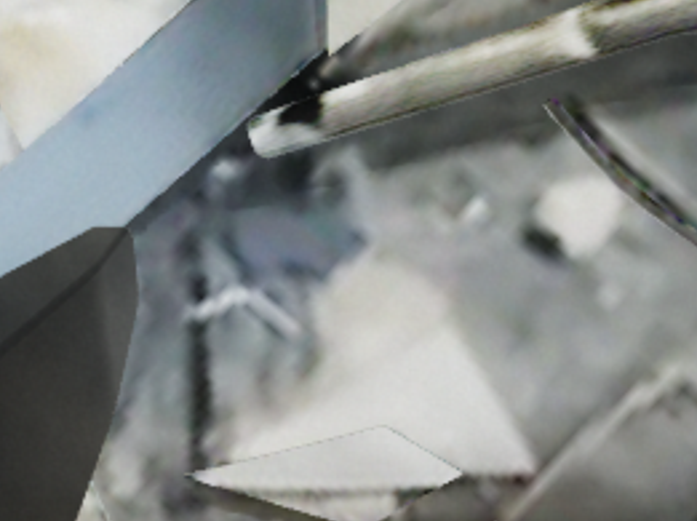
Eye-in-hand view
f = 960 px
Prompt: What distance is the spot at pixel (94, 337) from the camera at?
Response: 0.097 metres

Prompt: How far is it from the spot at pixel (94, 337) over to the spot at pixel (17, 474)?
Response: 0.017 metres

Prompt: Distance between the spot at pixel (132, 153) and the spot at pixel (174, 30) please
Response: 0.023 metres

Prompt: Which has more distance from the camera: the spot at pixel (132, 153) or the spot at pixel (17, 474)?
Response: The spot at pixel (132, 153)

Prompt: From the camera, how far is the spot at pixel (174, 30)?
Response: 0.165 metres

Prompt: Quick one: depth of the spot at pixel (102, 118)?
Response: 0.169 metres

